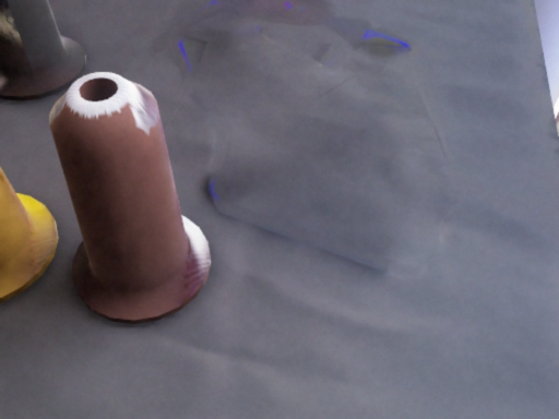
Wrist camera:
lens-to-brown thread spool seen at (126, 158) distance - 24.6 cm
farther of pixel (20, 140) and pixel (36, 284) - pixel (20, 140)
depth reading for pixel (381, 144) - 41.0 cm
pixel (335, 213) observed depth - 36.7 cm
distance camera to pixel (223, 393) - 28.9 cm
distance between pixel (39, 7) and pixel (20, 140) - 9.4 cm
